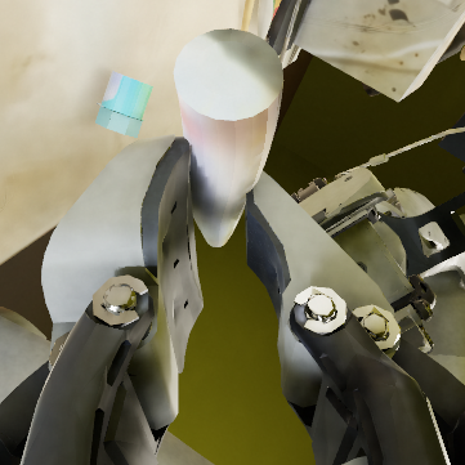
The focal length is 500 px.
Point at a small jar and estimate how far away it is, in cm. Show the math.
Pixel: (121, 88)
Edges: (113, 130), (133, 78)
Apparent span = √((133 - 113)² + (130 - 78)²) = 56 px
Actual span ≈ 3.2 cm
Distance = focal length · actual span / apparent span = 500 · 3.2 / 56 = 28.6 cm
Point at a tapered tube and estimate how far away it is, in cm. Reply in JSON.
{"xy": [227, 93], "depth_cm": 8.0}
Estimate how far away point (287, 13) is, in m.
0.504
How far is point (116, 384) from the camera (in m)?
0.072
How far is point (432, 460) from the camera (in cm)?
6.1
